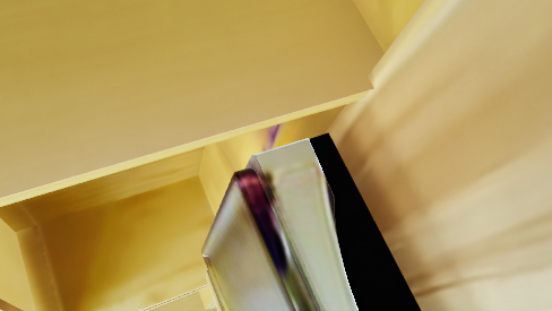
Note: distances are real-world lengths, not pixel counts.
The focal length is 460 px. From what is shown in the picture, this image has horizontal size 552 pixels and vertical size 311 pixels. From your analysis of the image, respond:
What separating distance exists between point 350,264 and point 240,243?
141mm

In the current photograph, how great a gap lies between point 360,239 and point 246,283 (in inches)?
6.90

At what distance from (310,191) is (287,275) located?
0.077 metres

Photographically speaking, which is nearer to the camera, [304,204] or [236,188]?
[304,204]

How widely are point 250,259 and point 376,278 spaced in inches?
5.47

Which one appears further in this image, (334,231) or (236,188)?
(236,188)

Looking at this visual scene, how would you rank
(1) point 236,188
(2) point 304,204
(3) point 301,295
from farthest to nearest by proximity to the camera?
1. (1) point 236,188
2. (2) point 304,204
3. (3) point 301,295

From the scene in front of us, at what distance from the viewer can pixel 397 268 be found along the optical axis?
412mm

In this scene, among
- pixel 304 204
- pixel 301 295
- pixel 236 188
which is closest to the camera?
pixel 301 295

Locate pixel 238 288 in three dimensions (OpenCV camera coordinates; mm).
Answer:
(-47, 167, 576)

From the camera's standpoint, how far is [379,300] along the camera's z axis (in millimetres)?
396

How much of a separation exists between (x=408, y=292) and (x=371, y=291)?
1.32 inches

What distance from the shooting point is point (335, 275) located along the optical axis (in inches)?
15.41

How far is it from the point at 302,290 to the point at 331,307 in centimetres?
2.7

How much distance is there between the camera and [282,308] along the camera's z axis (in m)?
0.433

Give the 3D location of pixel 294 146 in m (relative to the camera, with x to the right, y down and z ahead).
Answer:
(0.017, -0.008, 0.436)

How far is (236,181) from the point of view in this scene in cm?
42.7

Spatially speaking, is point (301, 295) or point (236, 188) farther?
point (236, 188)

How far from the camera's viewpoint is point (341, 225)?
41.8 centimetres

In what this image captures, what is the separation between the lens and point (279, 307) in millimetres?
439

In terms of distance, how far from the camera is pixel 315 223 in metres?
0.408

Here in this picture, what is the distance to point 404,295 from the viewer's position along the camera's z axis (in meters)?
0.402

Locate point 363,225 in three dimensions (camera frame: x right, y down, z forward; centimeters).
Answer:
(7.9, 6.3, 42.2)
